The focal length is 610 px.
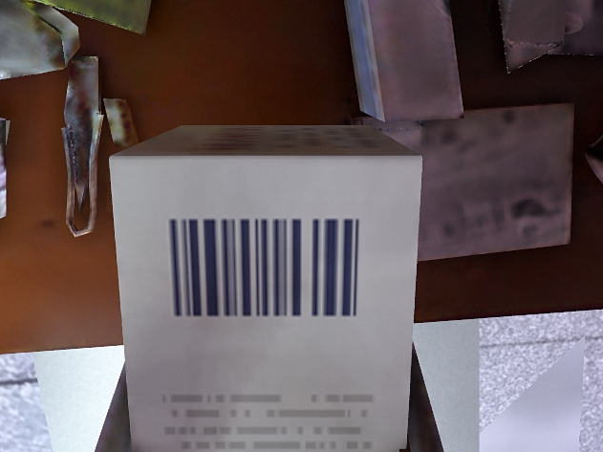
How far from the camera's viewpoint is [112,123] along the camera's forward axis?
0.730 ft

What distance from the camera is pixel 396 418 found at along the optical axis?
103 millimetres

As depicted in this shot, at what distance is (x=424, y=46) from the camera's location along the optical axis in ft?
0.53

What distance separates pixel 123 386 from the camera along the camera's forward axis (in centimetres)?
11.3

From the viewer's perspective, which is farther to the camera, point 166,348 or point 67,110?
point 67,110

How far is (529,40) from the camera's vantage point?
21.2cm

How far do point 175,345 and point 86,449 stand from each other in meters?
0.81

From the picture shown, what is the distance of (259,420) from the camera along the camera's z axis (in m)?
0.10

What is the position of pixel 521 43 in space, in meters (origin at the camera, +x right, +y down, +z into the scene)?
(0.076, -0.063, 0.213)

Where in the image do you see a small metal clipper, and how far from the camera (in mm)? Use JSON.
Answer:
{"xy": [75, 113], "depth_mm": 219}

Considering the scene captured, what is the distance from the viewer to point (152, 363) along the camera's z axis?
0.10m

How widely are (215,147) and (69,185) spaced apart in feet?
0.46

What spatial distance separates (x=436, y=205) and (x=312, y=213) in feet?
0.47

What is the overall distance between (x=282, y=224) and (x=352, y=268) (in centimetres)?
1.3

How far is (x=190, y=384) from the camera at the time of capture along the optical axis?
0.332 ft

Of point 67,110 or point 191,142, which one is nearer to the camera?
point 191,142

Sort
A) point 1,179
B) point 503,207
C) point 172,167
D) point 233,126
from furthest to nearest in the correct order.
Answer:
point 503,207
point 1,179
point 233,126
point 172,167

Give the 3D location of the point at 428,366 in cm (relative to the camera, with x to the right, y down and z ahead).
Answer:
(16.5, 18.2, 78.5)
